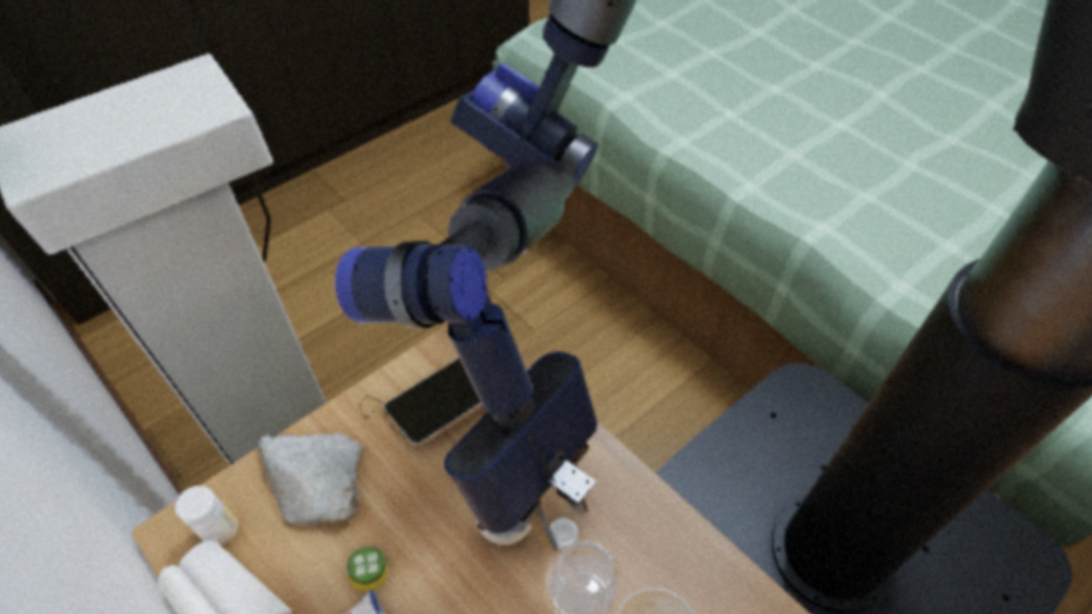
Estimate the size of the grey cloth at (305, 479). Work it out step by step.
Physical size ≈ 9.7 cm
Edges: (268, 480), (355, 478)
Size in the image = √((355 − 268)² + (480 − 478)²) = 87 px
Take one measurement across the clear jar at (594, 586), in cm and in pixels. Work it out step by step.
Physical size ≈ 7.5 cm
Edges: (545, 586), (624, 586)
Size in the image = 624 − 545 = 79 px
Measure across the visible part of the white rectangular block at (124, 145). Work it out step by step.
Physical size ≈ 13.9 cm
Edges: (102, 90), (151, 212)
Size in the image = √((151 − 102)² + (212 − 90)²) = 131 px
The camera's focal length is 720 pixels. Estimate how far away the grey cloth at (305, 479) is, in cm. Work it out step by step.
Distance from the camera = focal length × physical size / size in the image = 720 × 9.7 / 87 = 80.3 cm
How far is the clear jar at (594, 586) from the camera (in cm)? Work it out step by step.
Distance from the camera = focal length × physical size / size in the image = 720 × 7.5 / 79 = 68.4 cm
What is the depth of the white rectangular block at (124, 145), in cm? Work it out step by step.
Distance from the camera = focal length × physical size / size in the image = 720 × 13.9 / 131 = 76.4 cm
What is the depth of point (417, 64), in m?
2.24
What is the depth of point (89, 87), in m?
1.67
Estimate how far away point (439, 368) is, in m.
0.91
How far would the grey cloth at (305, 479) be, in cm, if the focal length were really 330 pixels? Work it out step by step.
Distance from the camera = focal length × physical size / size in the image = 330 × 9.7 / 87 = 36.8 cm
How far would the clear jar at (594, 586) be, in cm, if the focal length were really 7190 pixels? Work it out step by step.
Distance from the camera = focal length × physical size / size in the image = 7190 × 7.5 / 79 = 682.6 cm
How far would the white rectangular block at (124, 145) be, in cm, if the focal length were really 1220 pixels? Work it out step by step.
Distance from the camera = focal length × physical size / size in the image = 1220 × 13.9 / 131 = 129.5 cm
